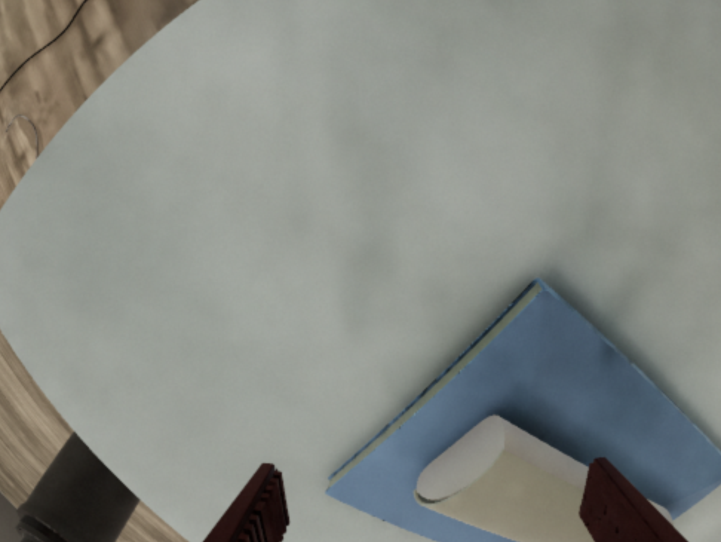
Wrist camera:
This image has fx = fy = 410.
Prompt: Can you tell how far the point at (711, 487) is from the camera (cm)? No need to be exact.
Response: 16 cm

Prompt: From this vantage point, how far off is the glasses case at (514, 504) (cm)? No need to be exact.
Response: 13 cm

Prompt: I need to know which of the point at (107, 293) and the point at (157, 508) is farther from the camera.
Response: the point at (157, 508)

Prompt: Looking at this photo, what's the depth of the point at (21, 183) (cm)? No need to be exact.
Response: 15 cm

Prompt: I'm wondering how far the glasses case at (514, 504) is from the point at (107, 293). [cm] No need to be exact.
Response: 20 cm

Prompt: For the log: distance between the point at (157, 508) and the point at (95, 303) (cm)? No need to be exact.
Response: 17 cm

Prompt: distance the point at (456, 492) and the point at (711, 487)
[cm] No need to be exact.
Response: 19 cm

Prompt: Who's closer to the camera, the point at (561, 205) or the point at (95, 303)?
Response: the point at (561, 205)

